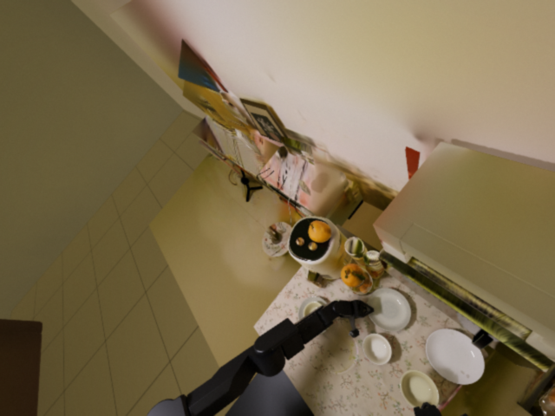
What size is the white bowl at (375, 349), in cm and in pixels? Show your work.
Real size ≈ 10.7 cm
Opposite edges: (367, 358), (386, 339)
Size in pixels = sqrt((386 - 367)^2 + (358 - 339)^2) = 27 px
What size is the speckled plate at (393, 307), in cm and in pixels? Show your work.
Real size ≈ 16.9 cm
Opposite edges: (374, 324), (403, 295)
Size in pixels = sqrt((403 - 374)^2 + (324 - 295)^2) = 41 px
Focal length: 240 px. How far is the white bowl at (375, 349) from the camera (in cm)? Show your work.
Depth = focal length * real size / size in pixels = 240 * 10.7 / 27 = 95.1 cm
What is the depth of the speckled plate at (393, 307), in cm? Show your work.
Depth = focal length * real size / size in pixels = 240 * 16.9 / 41 = 98.9 cm
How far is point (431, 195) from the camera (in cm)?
59.3
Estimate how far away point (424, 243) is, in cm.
55.4
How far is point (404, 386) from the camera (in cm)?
81.6
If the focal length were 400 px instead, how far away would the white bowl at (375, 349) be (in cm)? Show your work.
Depth = focal length * real size / size in pixels = 400 * 10.7 / 27 = 158.5 cm
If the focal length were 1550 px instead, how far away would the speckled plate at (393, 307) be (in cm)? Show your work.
Depth = focal length * real size / size in pixels = 1550 * 16.9 / 41 = 638.9 cm
